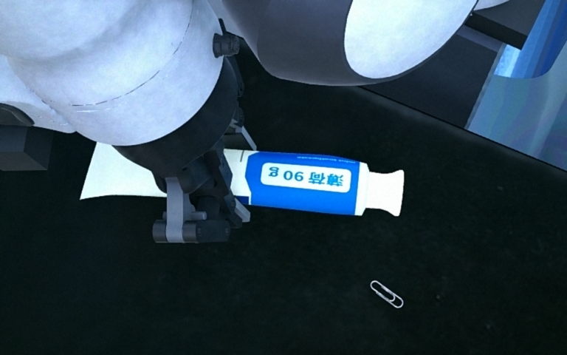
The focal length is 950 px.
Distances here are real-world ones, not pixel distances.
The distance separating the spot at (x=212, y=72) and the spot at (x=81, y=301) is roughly 28.6 centimeters.
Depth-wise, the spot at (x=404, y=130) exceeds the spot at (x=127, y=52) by 32.4 centimeters.
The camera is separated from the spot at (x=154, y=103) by 41.3 centimeters.
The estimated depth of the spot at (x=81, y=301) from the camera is 66.3 centimeters.
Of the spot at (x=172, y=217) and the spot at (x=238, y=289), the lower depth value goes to the spot at (x=172, y=217).
